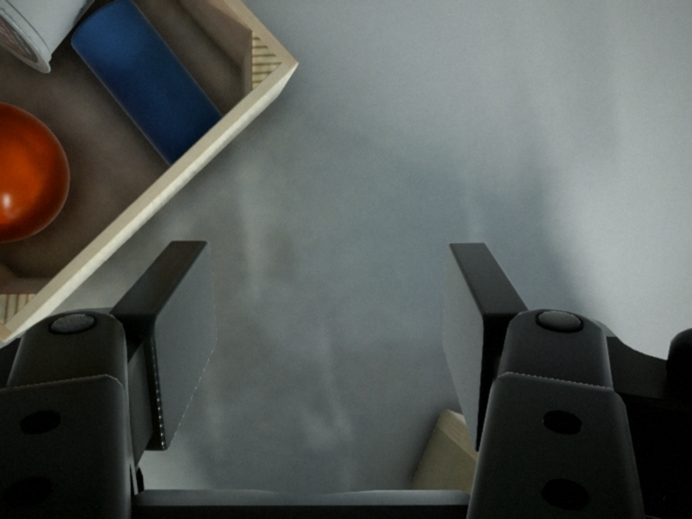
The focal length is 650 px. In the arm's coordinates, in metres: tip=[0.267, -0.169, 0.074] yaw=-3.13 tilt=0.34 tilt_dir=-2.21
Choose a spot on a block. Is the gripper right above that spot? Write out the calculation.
Block: pixel (119, 23)
Where the gripper would land: (260, 248)
Offset right in the picture ≈ -0.052 m
Offset up in the picture ≈ 0.083 m
Picture right, in the arm's axes = (cos(yaw), sin(yaw)) = (cos(-3.13), sin(-3.13)) = (-1.000, -0.012)
Picture up, in the arm's axes = (-sin(yaw), cos(yaw)) = (0.012, -1.000)
Move = offset right · picture right + offset up · picture up = -0.052 · (-1.000, -0.012) + 0.083 · (0.012, -1.000) = (0.053, -0.082) m
Goal = tip + move = (0.267, -0.169) + (0.053, -0.082) = (0.320, -0.251) m
Distance to move = √(0.053² + (-0.082)²) = 0.098 m
Lined up (within 0.02 m)? 0.098 ≥ 0.02, so no
